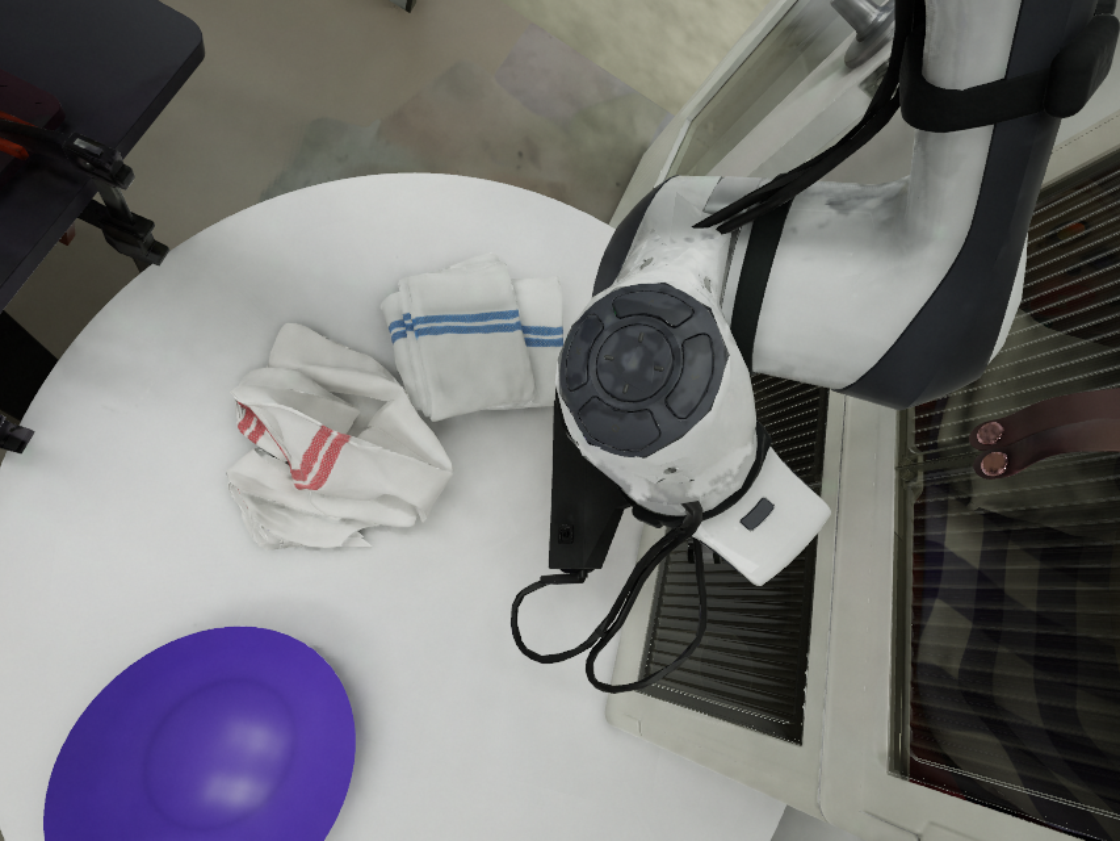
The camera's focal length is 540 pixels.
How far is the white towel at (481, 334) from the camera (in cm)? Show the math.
Real size ~ 20.1 cm
Opposite edges: (392, 345), (563, 324)
Size in pixels = sqrt((563 - 392)**2 + (345 - 324)**2) = 172 px
Depth = focal length * real size / size in pixels = 540 * 20.1 / 172 = 63.1 cm
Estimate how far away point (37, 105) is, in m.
0.432
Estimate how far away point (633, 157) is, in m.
1.894
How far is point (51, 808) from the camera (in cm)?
36.6
